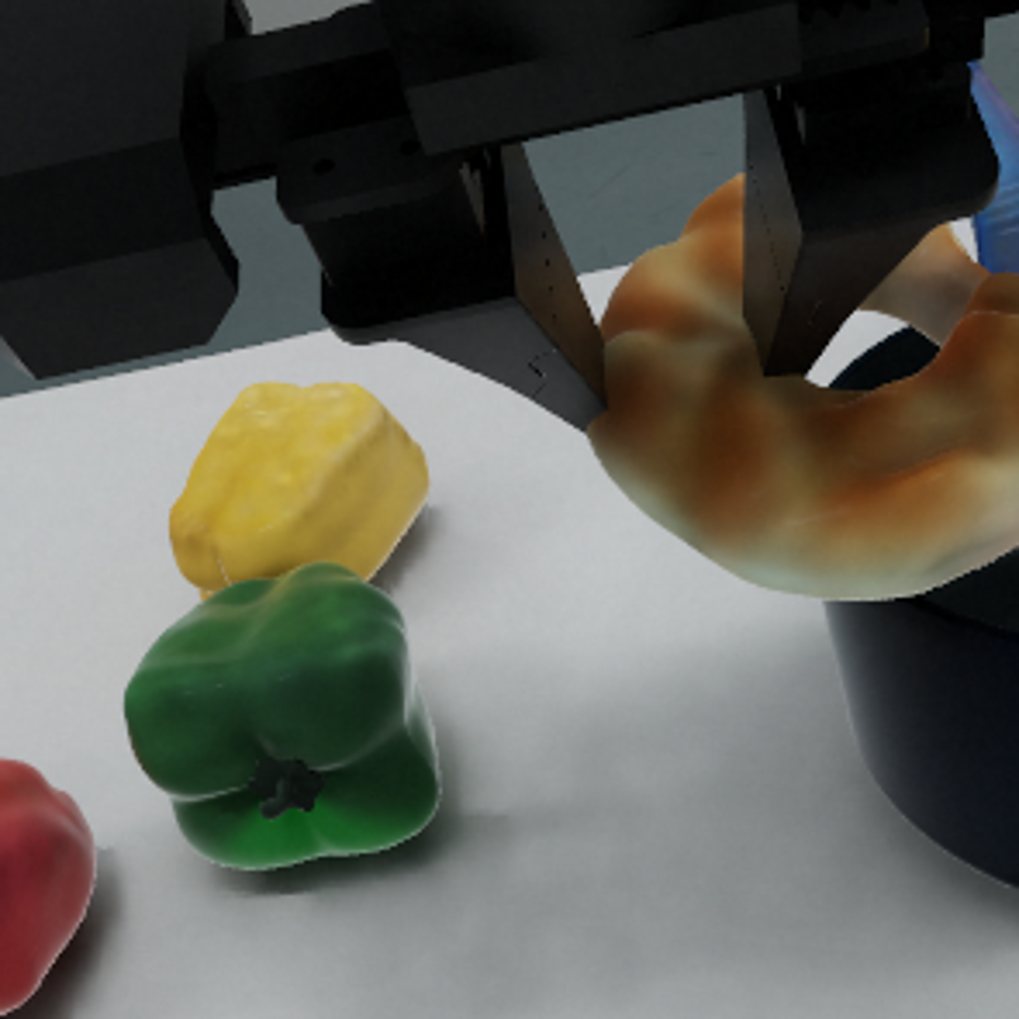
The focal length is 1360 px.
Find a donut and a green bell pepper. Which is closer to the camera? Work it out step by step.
Donut: at (1013, 461), depth ≈ 22.0 cm
Green bell pepper: at (278, 716), depth ≈ 32.6 cm
Comparison: 22.0 < 32.6
Answer: donut
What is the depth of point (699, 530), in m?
0.233
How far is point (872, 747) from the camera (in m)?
0.333
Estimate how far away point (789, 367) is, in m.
0.237
